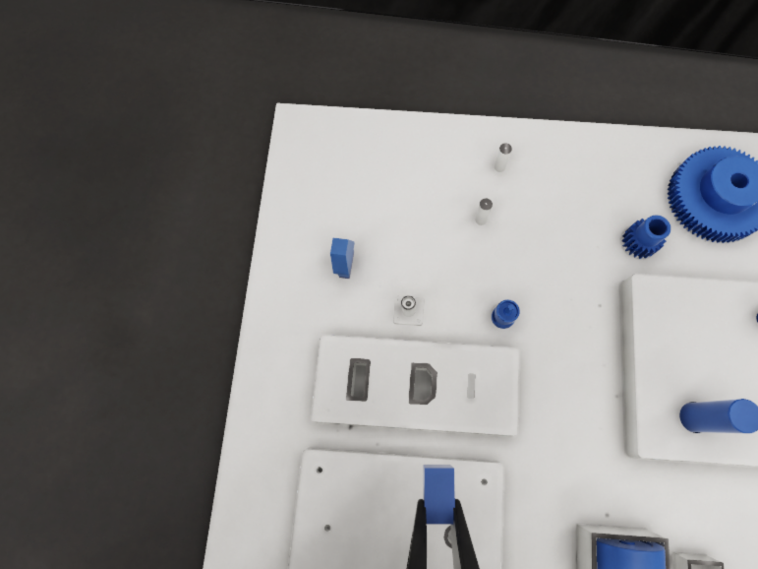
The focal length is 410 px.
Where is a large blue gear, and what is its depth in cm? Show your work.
Location: (725, 177)
Edges: (691, 154), (751, 234)
Apparent size = √((751 − 691)² + (234 − 154)²) = 100 px
Physical size ≈ 6.2 cm
Distance = focal length × physical size ÷ apparent size = 410 × 6.2 ÷ 100 = 25.4 cm
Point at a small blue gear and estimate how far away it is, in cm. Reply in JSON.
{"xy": [652, 227], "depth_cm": 25.1}
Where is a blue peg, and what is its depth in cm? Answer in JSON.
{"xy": [745, 420], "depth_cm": 19.0}
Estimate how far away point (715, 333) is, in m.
0.23
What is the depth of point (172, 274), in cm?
26.2
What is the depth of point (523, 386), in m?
0.24
